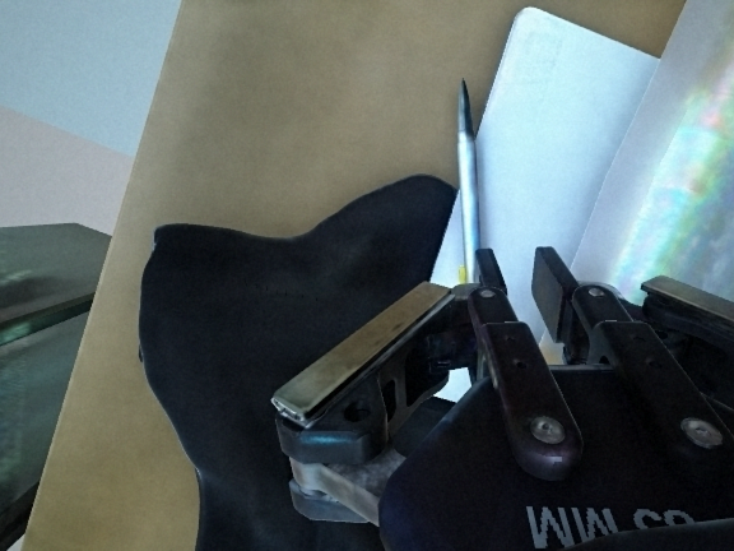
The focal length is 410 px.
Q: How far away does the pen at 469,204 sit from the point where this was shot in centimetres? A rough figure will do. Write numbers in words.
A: Nineteen centimetres.
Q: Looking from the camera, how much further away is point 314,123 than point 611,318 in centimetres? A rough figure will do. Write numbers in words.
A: Eleven centimetres.
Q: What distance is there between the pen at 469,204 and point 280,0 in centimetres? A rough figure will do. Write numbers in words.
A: Thirteen centimetres.
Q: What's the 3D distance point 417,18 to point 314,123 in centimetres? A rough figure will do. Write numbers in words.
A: Seven centimetres.
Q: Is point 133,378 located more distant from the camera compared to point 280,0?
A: Yes.
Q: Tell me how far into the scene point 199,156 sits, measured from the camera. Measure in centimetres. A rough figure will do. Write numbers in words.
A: Twenty-two centimetres.
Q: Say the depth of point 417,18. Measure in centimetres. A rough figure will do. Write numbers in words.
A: Twenty centimetres.
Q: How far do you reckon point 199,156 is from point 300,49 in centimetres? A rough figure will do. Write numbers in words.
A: Seven centimetres.
